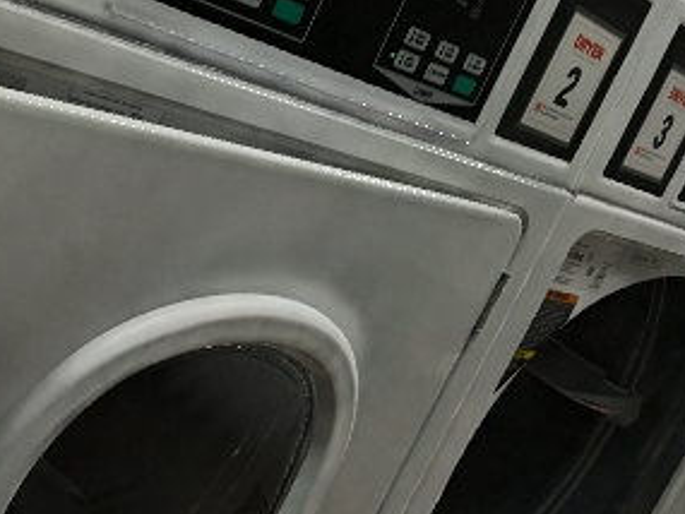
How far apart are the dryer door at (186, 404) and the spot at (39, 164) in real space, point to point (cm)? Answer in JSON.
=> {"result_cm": 23.4}
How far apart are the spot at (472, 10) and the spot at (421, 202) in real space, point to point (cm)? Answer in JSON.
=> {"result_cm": 13.3}
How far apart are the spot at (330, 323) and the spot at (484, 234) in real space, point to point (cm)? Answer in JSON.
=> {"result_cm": 17.6}
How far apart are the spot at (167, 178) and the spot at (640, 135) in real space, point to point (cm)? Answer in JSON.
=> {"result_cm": 53.4}
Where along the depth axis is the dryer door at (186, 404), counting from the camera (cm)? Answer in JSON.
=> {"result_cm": 77.3}
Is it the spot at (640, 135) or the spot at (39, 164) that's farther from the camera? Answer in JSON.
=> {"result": "spot at (640, 135)"}
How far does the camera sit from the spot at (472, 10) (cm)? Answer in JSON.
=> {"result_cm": 82.7}
